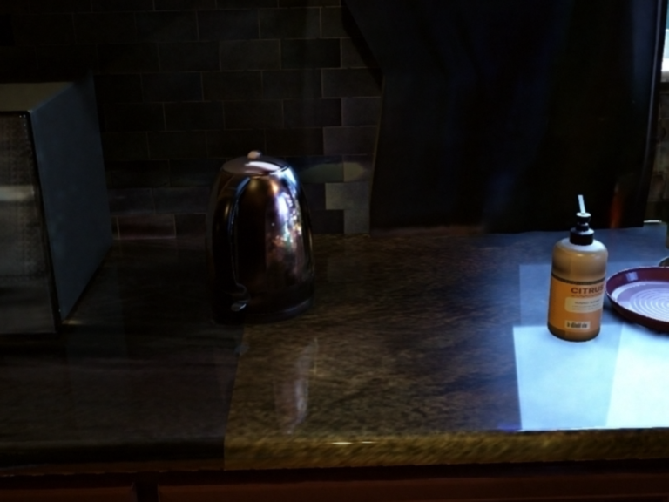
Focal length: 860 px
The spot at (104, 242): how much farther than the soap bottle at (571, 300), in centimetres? I'd say 29.5 cm.
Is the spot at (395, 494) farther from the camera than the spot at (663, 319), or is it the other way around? The spot at (663, 319), I'd say.
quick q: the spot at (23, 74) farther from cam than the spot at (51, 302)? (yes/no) yes
